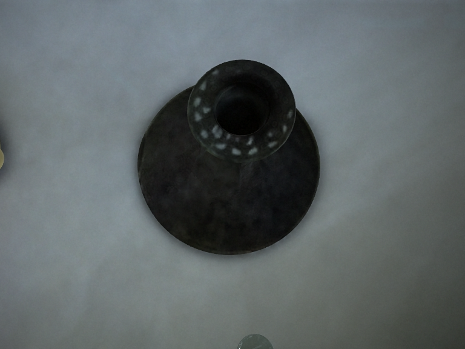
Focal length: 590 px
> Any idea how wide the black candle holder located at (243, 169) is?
About 10 cm
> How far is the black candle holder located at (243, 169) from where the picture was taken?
About 28 cm
